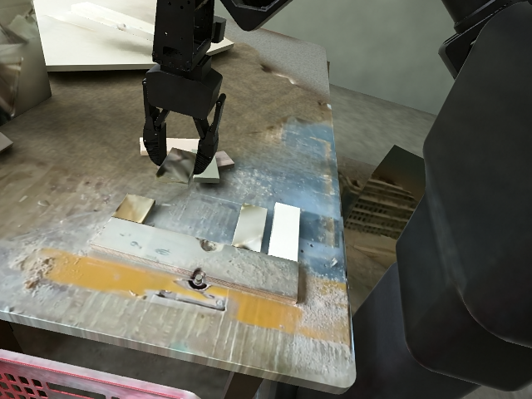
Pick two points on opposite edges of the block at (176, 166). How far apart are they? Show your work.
Physical span ≈ 4.6 cm
Endpoints: (162, 163), (192, 171)
Span in pixels = √((192 - 162)² + (171 - 163)²) = 31 px
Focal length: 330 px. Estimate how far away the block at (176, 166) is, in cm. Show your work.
Distance = focal length × physical span / span in pixels = 330 × 4.6 / 31 = 49.0 cm
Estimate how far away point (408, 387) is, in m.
0.49
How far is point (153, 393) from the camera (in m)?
0.49
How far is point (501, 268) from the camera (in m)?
0.26
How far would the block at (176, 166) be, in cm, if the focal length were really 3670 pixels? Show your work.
Distance = focal length × physical span / span in pixels = 3670 × 4.6 / 31 = 544.6 cm
